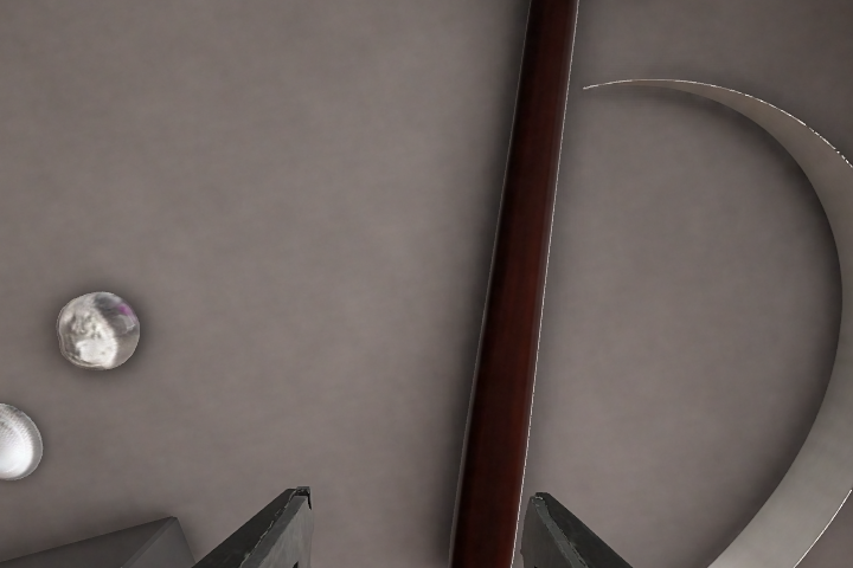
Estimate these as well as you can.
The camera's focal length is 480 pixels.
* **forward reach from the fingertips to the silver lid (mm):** 61
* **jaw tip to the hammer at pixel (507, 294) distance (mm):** 75
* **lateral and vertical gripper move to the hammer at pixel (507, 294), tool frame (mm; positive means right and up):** 26, 24
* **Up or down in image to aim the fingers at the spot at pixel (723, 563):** down
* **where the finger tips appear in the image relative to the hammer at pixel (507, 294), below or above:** below
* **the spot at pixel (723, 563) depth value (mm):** 170
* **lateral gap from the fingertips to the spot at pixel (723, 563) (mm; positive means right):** 109
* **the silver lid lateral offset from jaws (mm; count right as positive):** -151
